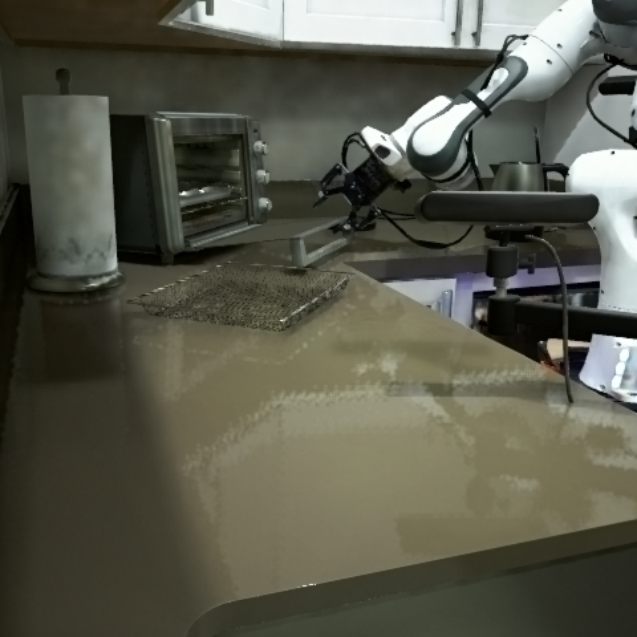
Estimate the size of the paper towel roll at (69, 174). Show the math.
Physical size ≈ 28.8 cm
Edge pixels: (65, 94), (75, 281)
Apparent size = √((75 - 65)² + (281 - 94)²) = 187 px
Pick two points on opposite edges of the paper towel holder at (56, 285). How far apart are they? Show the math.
Physical size ≈ 16.0 cm
Edge pixels: (26, 283), (127, 279)
Apparent size = √((127 - 26)² + (283 - 279)²) = 101 px
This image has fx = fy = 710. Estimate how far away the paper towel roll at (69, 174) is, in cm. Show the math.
Depth = focal length · physical size / apparent size = 710 · 28.8 / 187 = 109.3 cm
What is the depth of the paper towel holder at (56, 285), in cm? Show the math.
Depth = focal length · physical size / apparent size = 710 · 16.0 / 101 = 112.5 cm
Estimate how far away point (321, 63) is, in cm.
194.8
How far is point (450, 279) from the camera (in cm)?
152.5
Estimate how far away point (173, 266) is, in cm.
135.8
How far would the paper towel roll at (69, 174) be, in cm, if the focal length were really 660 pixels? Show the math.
Depth = focal length · physical size / apparent size = 660 · 28.8 / 187 = 101.6 cm
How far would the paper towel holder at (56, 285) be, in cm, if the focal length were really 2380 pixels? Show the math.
Depth = focal length · physical size / apparent size = 2380 · 16.0 / 101 = 377.0 cm
